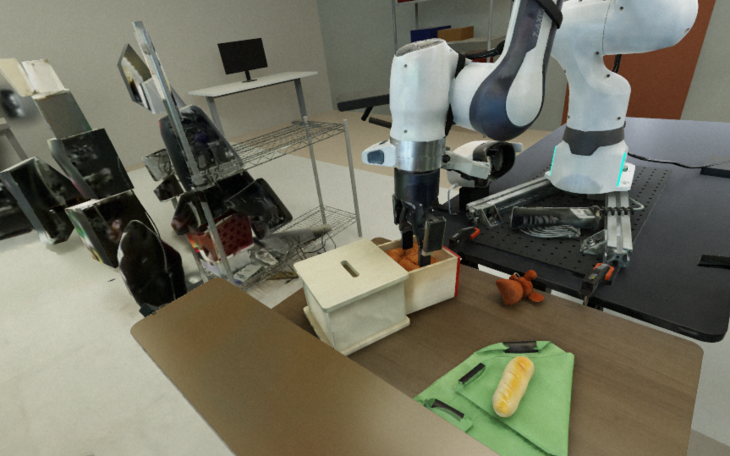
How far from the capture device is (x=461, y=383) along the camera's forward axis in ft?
1.686

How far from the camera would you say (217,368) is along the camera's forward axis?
445 millimetres

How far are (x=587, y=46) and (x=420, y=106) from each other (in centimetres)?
45.9

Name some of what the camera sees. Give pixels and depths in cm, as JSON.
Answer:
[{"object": "orange plush toy", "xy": [510, 296], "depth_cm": 64.6}, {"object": "yellow toy bread", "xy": [509, 400], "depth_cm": 46.1}, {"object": "wooden drawer box", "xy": [344, 277], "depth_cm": 60.4}]

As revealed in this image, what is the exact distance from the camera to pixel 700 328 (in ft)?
1.823

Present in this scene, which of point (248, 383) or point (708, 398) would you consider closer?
point (248, 383)

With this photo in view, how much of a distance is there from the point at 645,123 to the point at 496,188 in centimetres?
81.5

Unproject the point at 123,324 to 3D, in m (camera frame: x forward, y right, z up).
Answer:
(1.858, -1.220, -0.489)

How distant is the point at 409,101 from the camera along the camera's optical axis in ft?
1.729

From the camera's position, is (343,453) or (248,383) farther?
(248,383)

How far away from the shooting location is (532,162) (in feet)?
4.002

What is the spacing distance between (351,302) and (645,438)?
0.400 metres

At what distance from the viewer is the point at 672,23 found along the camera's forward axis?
0.652m

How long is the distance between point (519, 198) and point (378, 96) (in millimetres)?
426

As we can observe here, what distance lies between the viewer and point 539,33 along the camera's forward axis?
1.548 ft

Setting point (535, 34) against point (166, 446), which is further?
point (166, 446)

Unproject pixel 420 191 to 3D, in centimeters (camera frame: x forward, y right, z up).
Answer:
(59.0, 8.9, 5.7)

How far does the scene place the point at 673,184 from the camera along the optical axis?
96.6 cm
